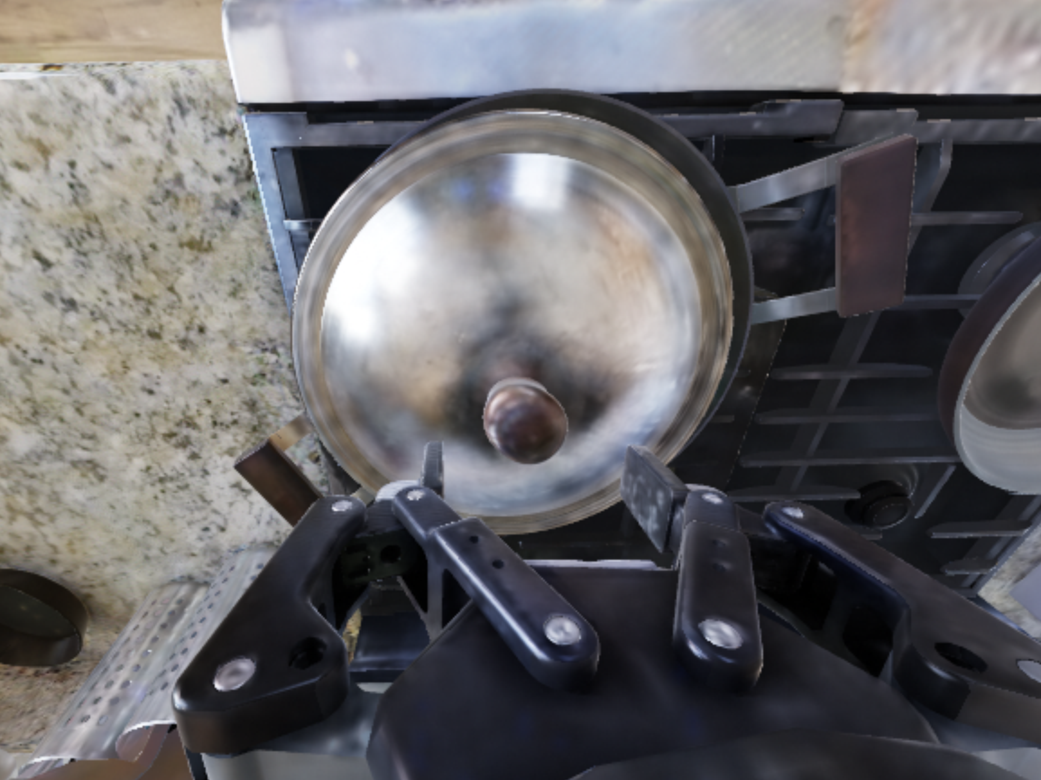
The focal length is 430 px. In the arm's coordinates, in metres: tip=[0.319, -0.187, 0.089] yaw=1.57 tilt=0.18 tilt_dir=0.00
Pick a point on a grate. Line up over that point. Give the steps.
Grate: pixel (812, 416)
Spot straight below the gripper: (521, 415)
Offset right in the picture ~ 0.278 m
Offset up in the picture ~ -0.077 m
Picture right, in the arm's axes = (cos(yaw), sin(yaw)) = (cos(1.57), sin(1.57)) = (0.001, 1.000)
Picture up, in the arm's axes = (-sin(yaw), cos(yaw)) = (-1.000, 0.001)
Move = offset right * picture right + offset up * picture up = 0.278 * (0.001, 1.000) + (-0.077) * (-1.000, 0.001) = (0.077, 0.278) m
Target = tip + move = (0.319, -0.187) + (0.077, 0.278) = (0.396, 0.091) m
Length of the move = sqrt(0.077**2 + 0.278**2) = 0.288 m
Lined up before moving (within 0.02 m)? 0.288 >= 0.02, so no
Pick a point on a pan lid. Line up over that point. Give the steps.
Pan lid: pixel (509, 300)
Spot straight below the gripper: (521, 415)
Offset right in the picture ~ -0.005 m
Offset up in the picture ~ 0.042 m
Picture right, in the arm's axes = (cos(yaw), sin(yaw)) = (cos(1.57), sin(1.57)) = (0.001, 1.000)
Picture up, in the arm's axes = (-sin(yaw), cos(yaw)) = (-1.000, 0.001)
Move = offset right * picture right + offset up * picture up = -0.005 * (0.001, 1.000) + 0.042 * (-1.000, 0.001) = (-0.042, -0.005) m
Target = tip + move = (0.319, -0.187) + (-0.042, -0.005) = (0.277, -0.192) m
Length of the move = sqrt((-0.042)**2 + (-0.005)**2) = 0.042 m
Lined up before moving (within 0.02 m)? 0.042 >= 0.02, so no
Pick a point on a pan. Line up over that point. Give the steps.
Pan: pixel (883, 239)
Spot straight below the gripper: (521, 415)
Offset right in the picture ~ 0.168 m
Offset up in the picture ~ 0.075 m
Picture right, in the arm's axes = (cos(yaw), sin(yaw)) = (cos(1.57), sin(1.57)) = (0.001, 1.000)
Picture up, in the arm's axes = (-sin(yaw), cos(yaw)) = (-1.000, 0.001)
Move = offset right * picture right + offset up * picture up = 0.168 * (0.001, 1.000) + 0.075 * (-1.000, 0.001) = (-0.075, 0.168) m
Target = tip + move = (0.319, -0.187) + (-0.075, 0.168) = (0.244, -0.019) m
Length of the move = sqrt((-0.075)**2 + 0.168**2) = 0.184 m
Lined up before moving (within 0.02 m)? 0.184 >= 0.02, so no
